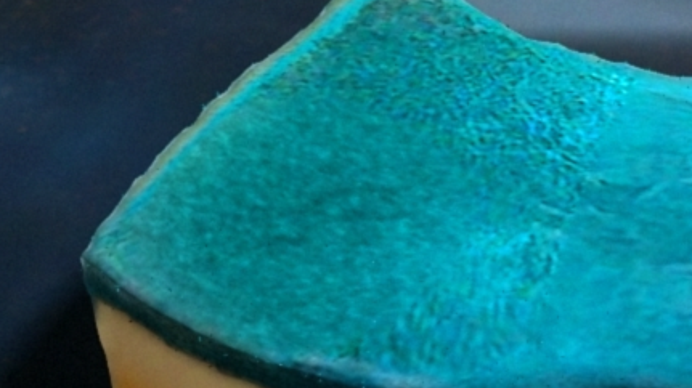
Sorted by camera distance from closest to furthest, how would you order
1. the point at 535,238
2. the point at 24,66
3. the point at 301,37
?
the point at 535,238 < the point at 301,37 < the point at 24,66

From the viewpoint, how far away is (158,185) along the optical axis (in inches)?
22.16

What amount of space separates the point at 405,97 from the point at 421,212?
22 millimetres

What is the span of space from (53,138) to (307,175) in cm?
6.3

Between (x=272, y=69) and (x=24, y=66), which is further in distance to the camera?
(x=24, y=66)

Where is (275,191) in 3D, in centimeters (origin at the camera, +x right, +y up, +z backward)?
(-0.8, 0.0, -55.9)

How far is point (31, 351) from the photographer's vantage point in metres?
0.581

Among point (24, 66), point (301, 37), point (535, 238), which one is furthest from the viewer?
point (24, 66)

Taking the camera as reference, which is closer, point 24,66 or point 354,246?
point 354,246

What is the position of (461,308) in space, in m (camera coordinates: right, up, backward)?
(0.013, -0.013, -0.542)

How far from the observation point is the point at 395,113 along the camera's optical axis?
569 millimetres

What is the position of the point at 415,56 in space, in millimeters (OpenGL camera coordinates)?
(9, 17, -577)

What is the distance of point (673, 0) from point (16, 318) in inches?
4.07

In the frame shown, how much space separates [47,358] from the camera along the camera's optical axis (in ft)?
1.902

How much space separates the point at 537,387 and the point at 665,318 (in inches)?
0.67

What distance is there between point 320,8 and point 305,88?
0.058 metres

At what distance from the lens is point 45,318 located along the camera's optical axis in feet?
1.921

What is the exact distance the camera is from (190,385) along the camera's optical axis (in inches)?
21.84

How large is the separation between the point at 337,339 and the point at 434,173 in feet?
0.093

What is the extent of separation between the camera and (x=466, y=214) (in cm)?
55.3

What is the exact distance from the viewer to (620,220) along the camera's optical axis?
1.804 feet

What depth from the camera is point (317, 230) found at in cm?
55.3

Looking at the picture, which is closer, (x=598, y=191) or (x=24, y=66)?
(x=598, y=191)
